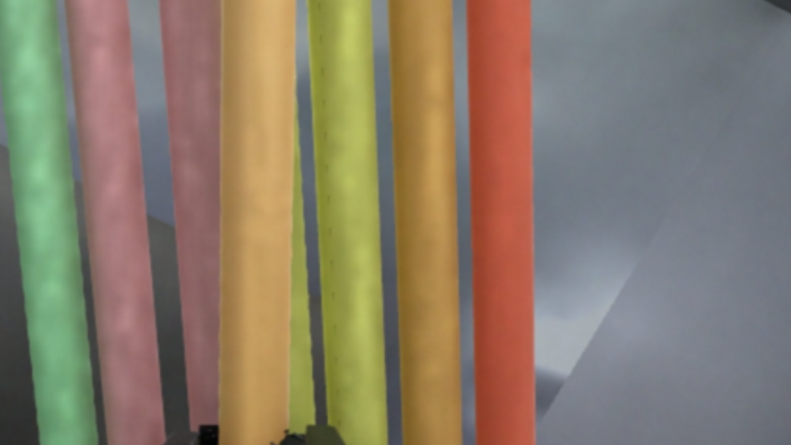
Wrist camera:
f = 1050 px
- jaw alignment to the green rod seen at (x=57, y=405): left: 2.0 cm, then up: 0.1 cm
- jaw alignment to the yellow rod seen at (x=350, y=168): right: 0.8 cm, then up: 2.4 cm
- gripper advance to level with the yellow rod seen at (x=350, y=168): 1.6 cm
